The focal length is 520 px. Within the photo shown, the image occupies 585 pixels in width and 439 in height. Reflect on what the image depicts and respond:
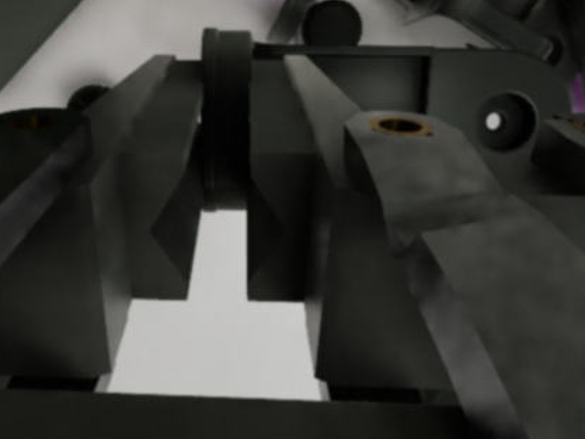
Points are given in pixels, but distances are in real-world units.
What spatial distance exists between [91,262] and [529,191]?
4.2 centimetres

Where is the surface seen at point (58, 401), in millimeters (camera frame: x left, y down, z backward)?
(12, 9, -24)

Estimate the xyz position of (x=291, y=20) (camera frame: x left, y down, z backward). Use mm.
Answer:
(1, -64, -164)

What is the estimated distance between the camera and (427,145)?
0.047 m

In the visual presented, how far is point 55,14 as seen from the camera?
17.5cm

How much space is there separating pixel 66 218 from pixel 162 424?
0.029 m

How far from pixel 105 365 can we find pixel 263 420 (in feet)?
0.124

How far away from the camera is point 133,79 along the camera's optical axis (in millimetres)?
85

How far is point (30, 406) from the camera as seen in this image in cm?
2.4

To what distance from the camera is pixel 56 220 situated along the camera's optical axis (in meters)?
0.047

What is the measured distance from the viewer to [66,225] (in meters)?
0.047

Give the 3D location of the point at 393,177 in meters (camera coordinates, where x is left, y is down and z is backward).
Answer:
(-0.008, -0.003, -0.042)

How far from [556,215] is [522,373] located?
0.107ft

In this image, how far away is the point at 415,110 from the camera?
0.132 meters

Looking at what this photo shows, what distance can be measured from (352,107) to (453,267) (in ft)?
0.160

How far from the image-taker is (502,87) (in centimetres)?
12.8

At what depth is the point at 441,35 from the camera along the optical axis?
0.556 ft

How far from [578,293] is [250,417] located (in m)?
0.017
